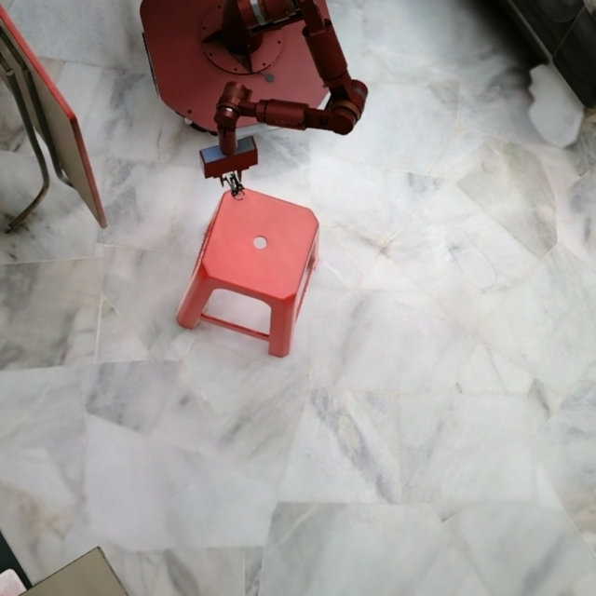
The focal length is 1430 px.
Judging by eye, the red plastic stool near (232, 257) is 12.7 feet from the camera.
The folded table near (20, 62) is at a depth of 11.0 feet.
Between the surface at (108, 564) and the surface at (296, 260), the one more in the foreground is the surface at (108, 564).
The real-world distance between the surface at (108, 564) and the folded table near (20, 62) is approximately 3.9 feet.
